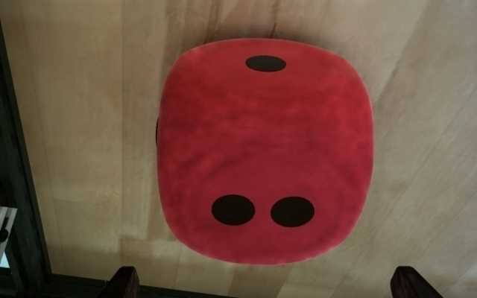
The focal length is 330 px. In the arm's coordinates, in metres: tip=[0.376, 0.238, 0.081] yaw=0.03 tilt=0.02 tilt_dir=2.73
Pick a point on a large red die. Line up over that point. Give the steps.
Large red die: pixel (243, 139)
Where the gripper would land: (261, 215)
Error right in the picture ~ -0.007 m
Error up in the picture ~ 0.034 m
Picture right, in the arm's axes = (cos(yaw), sin(yaw)) = (cos(0.03), sin(0.03)) = (1.000, 0.030)
Picture up, in the arm's axes = (-sin(yaw), cos(yaw)) = (-0.030, 1.000)
Move = error right * picture right + error up * picture up = -0.007 * (1.000, 0.030) + 0.034 * (-0.030, 1.000) = (-0.008, 0.034) m
Target = tip + move = (0.376, 0.238) + (-0.008, 0.034) = (0.368, 0.272) m
Distance to move = sqrt((-0.008)**2 + 0.034**2) = 0.035 m
Lined up before moving (within 0.02 m)? 0.035 >= 0.02, so no
